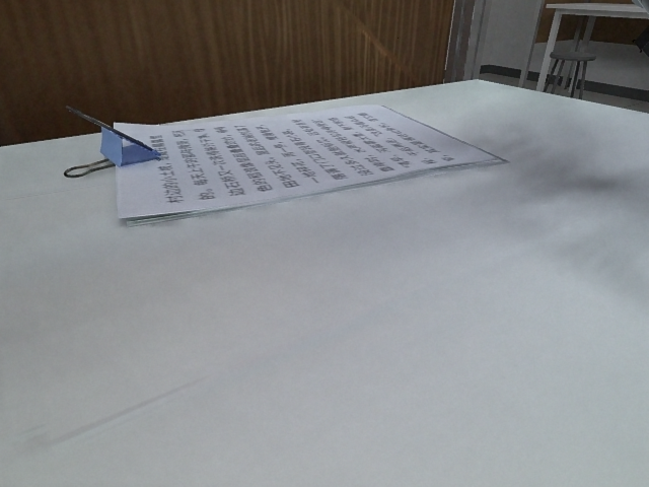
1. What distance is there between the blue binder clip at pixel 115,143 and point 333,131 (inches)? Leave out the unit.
7.9
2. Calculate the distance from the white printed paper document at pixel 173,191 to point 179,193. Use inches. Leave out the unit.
0.2
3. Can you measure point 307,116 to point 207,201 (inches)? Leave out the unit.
9.1
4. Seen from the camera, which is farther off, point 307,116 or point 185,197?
point 307,116
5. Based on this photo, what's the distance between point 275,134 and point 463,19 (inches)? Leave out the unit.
17.7
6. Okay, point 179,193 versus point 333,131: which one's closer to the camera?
point 179,193
